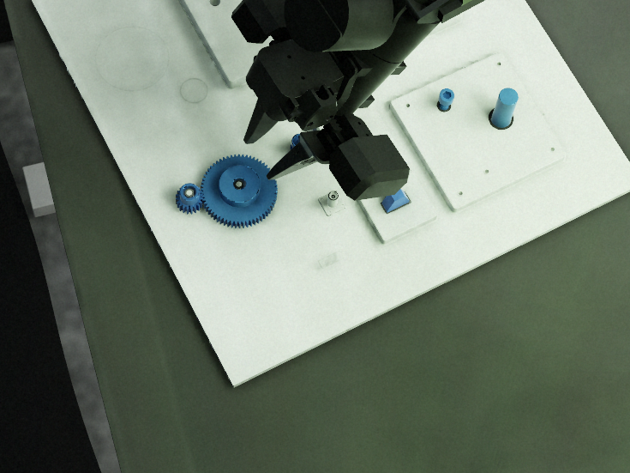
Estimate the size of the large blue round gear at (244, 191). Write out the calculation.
True size ≈ 6.1 cm
Edge pixels: (202, 191), (277, 191)
Size in pixels = 277 − 202 = 75 px
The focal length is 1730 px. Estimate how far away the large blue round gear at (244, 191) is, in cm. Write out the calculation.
Depth = focal length × true size / size in pixels = 1730 × 6.1 / 75 = 140.7 cm
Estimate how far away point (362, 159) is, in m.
1.30
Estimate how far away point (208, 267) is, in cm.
138.5
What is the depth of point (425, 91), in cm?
146.7
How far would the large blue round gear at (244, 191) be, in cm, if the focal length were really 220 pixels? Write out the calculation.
Depth = focal length × true size / size in pixels = 220 × 6.1 / 75 = 17.9 cm
